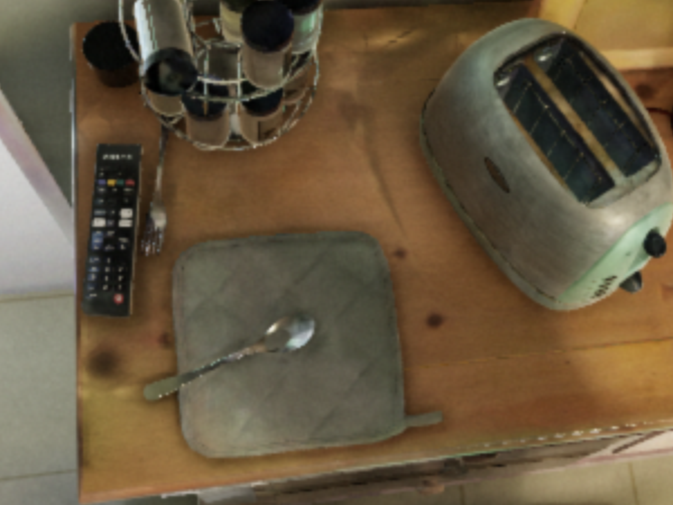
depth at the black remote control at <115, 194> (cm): 103
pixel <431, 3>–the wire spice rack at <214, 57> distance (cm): 26
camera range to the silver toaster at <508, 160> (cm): 90
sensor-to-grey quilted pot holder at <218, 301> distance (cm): 102
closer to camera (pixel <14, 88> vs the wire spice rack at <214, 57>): wire spice rack at <214, 57>
